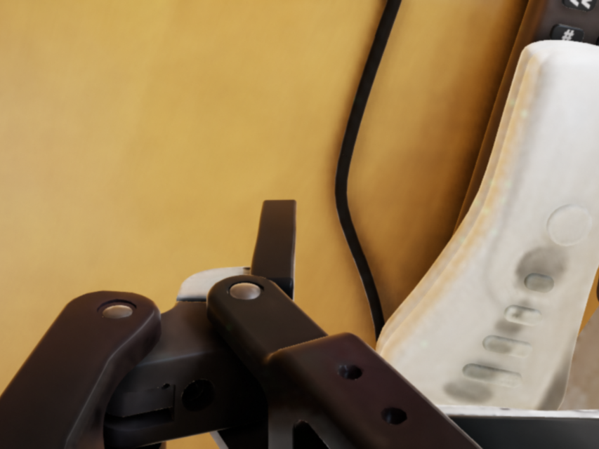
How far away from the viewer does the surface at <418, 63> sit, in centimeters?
about 26.7 cm
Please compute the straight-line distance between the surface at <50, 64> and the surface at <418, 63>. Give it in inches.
about 4.8 in
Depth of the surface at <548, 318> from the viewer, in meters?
about 0.259 m
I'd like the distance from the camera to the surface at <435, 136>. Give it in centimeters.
about 28.1 cm
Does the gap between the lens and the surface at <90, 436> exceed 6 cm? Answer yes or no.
yes
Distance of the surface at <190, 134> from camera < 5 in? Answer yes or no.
no
